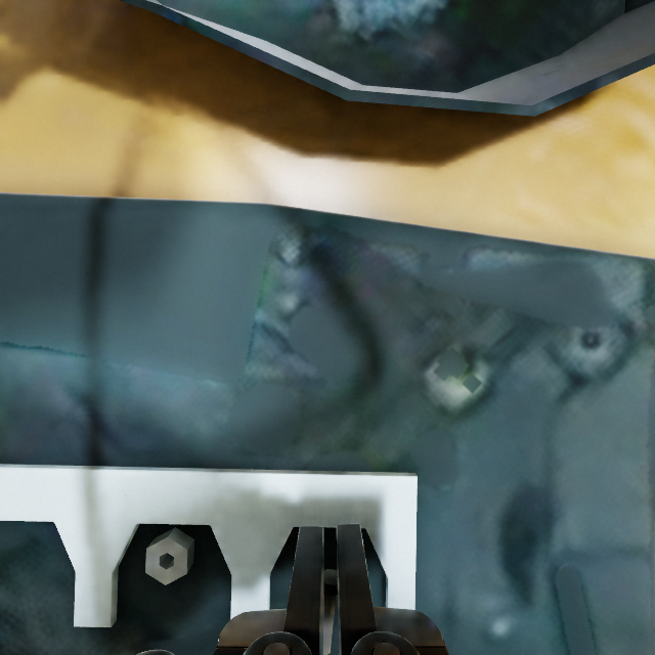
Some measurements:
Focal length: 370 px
Tell me the sideways offset of the white slotted plastic strip at (81, 498) relative to the end effector.
Options: 8 cm right | 8 cm left
8 cm left
What translation, sideways and vertical only, points the jaws at the steel nut at (167, 567)?
Options: 5 cm right / 1 cm down | 5 cm left / 1 cm down
5 cm left / 1 cm down
How far away does the steel nut at (167, 567) sit from the point where this was shot?
Options: 8 cm | 12 cm | 18 cm | 28 cm
12 cm
up or down in the cam view to aim at the white slotted plastic strip at (81, 498)
Options: down | up
up
